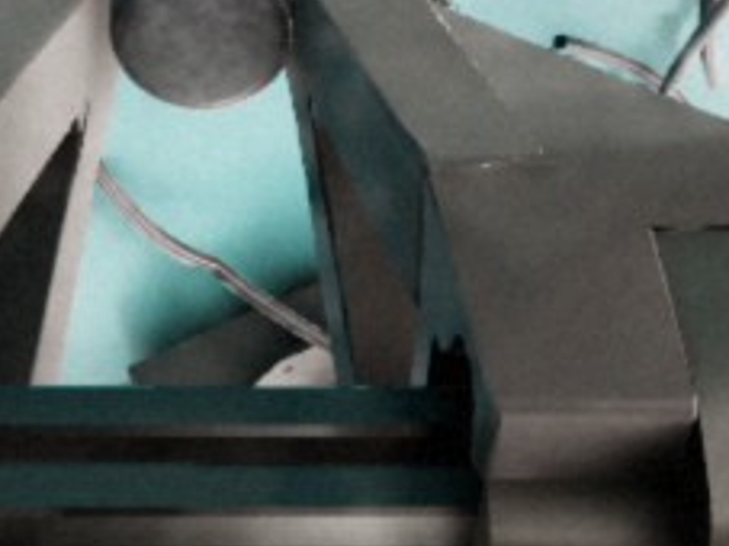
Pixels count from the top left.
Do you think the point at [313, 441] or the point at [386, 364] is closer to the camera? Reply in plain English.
Of the point at [313, 441] and the point at [386, 364], the one in front from the camera's view is the point at [313, 441].
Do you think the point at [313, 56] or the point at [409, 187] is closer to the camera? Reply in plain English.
Of the point at [313, 56] and the point at [409, 187], the one in front from the camera's view is the point at [409, 187].
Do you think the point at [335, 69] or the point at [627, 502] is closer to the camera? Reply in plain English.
Of the point at [335, 69] and the point at [627, 502], the one in front from the camera's view is the point at [627, 502].
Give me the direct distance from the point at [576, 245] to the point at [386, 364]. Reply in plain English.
A string stretched from the point at [576, 245] to the point at [386, 364] would measure 44 millimeters.
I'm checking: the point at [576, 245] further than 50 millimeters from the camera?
yes
